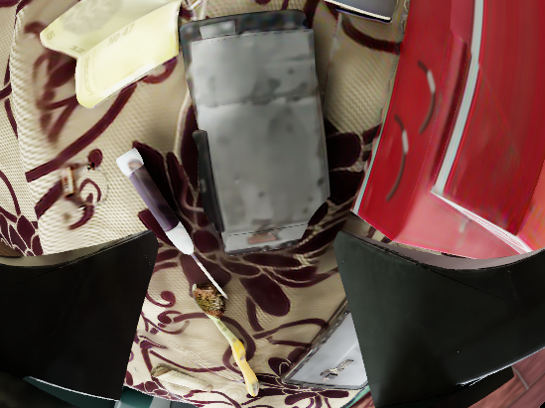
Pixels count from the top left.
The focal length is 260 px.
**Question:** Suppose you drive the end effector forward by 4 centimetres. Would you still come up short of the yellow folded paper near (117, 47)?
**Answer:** yep

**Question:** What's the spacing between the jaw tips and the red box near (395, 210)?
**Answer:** 7.7 centimetres

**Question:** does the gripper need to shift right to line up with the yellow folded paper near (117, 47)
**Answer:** nope

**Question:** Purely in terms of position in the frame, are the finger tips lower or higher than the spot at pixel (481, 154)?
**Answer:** lower

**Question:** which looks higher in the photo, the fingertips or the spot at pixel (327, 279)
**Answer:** the fingertips

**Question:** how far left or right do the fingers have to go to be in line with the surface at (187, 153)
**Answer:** left: 3.5 centimetres

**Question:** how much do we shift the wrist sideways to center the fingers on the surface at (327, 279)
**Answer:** right: 6.0 centimetres

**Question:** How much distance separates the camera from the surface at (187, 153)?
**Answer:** 15.0 centimetres

